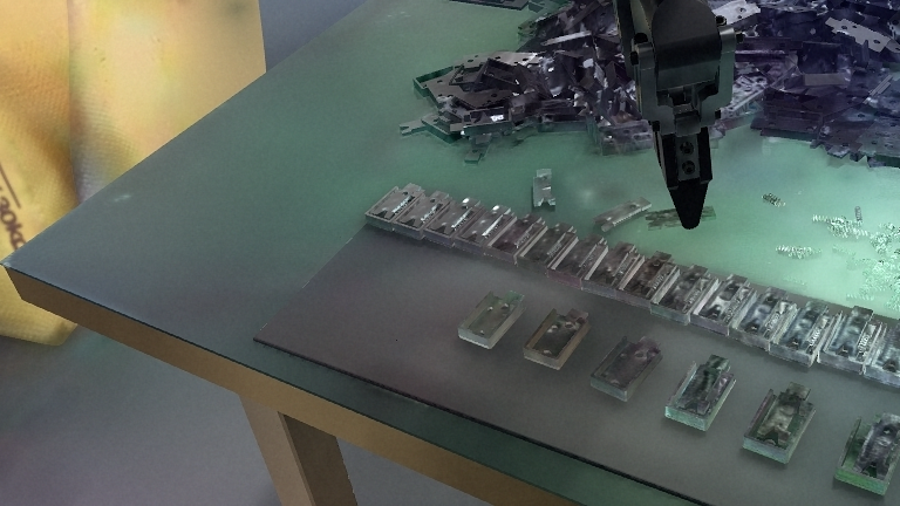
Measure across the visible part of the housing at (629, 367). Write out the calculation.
Actual span ~ 2.0 cm
Endpoints: (610, 351), (644, 379)
Span in pixels = sqrt((644 - 610)**2 + (379 - 351)**2) = 44 px
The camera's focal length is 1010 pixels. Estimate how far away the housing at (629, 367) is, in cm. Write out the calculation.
Depth = focal length * actual span / span in pixels = 1010 * 2.0 / 44 = 45.9 cm
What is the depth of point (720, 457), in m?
0.40
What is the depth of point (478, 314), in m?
0.49
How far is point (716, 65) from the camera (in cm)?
38.4
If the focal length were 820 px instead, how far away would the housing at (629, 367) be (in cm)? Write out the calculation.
Depth = focal length * actual span / span in pixels = 820 * 2.0 / 44 = 37.3 cm
